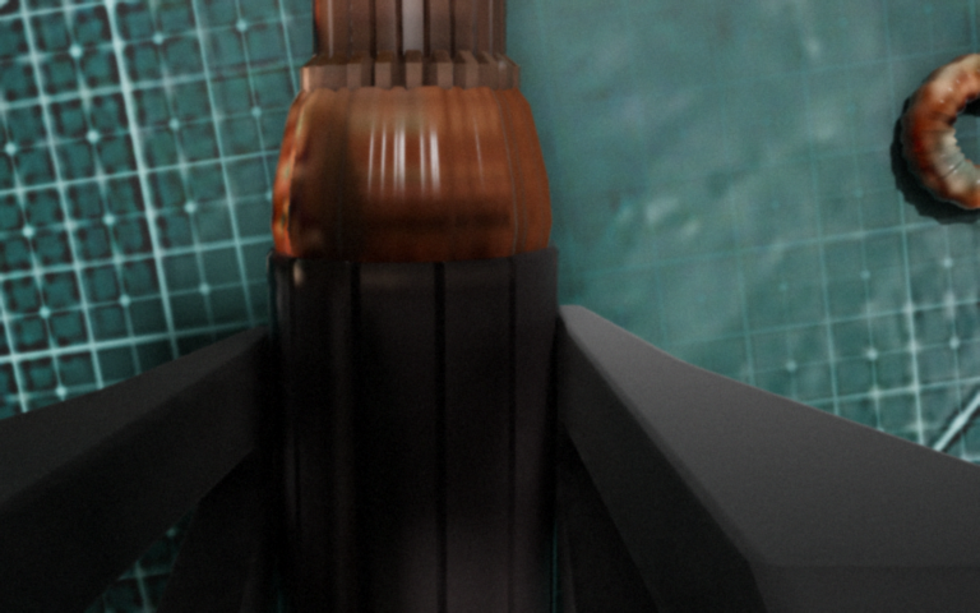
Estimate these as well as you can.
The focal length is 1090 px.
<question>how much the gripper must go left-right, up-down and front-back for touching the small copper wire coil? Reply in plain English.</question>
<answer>The three-part move needed to put the fingertips on the small copper wire coil is 5.9cm to the right, 1.7cm up and 1.3cm forward.</answer>
